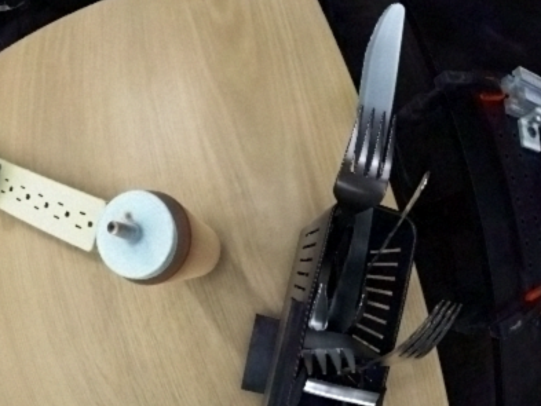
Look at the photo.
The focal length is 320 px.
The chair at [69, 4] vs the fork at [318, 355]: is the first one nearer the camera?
No.
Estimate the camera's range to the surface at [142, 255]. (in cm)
I'd estimate 13.5 cm.
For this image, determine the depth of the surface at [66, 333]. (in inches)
10.5 in, roughly.
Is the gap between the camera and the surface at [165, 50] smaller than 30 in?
Yes.
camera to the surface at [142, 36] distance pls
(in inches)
Roughly 12.9 in from the viewpoint.
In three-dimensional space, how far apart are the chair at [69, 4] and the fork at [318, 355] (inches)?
Approximately 69.5 in.
